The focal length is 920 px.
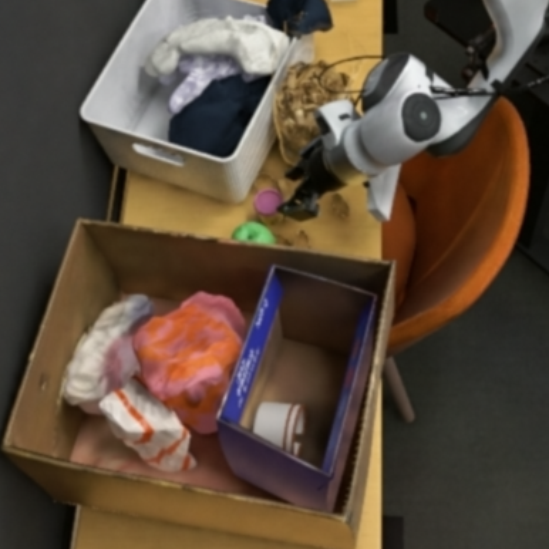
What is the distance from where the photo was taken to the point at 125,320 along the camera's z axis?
1.413 metres

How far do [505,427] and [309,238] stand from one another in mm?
859

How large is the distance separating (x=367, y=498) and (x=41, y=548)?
49.0cm

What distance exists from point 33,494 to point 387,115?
2.446ft

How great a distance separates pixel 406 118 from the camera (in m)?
1.246

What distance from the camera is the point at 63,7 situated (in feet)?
4.911

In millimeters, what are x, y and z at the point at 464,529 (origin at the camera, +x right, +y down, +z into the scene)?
(428, 574, 2079)

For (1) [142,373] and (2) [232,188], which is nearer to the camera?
(1) [142,373]

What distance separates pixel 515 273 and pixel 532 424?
395 mm

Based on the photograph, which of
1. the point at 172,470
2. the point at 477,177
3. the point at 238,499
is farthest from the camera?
the point at 477,177

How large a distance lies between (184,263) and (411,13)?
1.630 meters

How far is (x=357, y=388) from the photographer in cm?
132.9

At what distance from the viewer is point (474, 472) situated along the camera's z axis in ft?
6.992

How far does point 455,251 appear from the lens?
173.6 centimetres

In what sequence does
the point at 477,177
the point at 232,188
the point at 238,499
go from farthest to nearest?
the point at 477,177, the point at 232,188, the point at 238,499

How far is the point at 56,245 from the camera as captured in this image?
1475 millimetres

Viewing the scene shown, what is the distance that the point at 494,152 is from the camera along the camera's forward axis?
5.457ft

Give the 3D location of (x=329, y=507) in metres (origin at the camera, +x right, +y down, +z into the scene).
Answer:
(0.078, 0.331, 1.324)

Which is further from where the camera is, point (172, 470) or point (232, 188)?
point (232, 188)

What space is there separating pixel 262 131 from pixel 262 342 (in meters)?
0.448

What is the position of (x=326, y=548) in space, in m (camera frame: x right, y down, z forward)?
(0.077, 0.403, 1.372)

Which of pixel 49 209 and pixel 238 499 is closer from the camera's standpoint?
pixel 238 499

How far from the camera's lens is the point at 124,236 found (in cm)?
136.6
